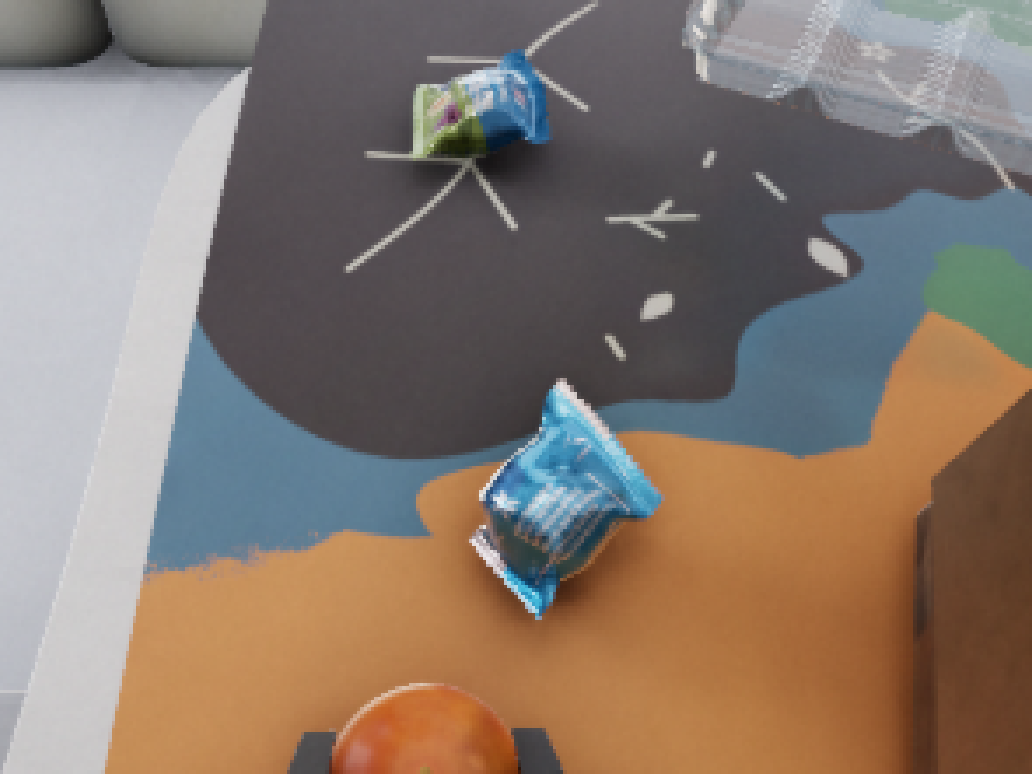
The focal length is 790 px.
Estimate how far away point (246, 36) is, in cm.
150.2
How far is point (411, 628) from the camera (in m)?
0.206
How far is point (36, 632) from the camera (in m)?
0.957
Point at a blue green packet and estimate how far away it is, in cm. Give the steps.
Pixel: (474, 110)
Opposite edges: (413, 123), (545, 92)
Size in pixels = √((545 - 413)² + (123 - 92)²) = 136 px
True size ≈ 5.1 cm
Depth = focal length · true size / size in pixels = 790 · 5.1 / 136 = 29.6 cm
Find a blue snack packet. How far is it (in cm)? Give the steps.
Pixel: (557, 488)
Opposite edges: (483, 558), (615, 439)
Size in pixels = √((615 - 483)² + (558 - 439)²) = 178 px
True size ≈ 4.7 cm
Depth = focal length · true size / size in pixels = 790 · 4.7 / 178 = 20.9 cm
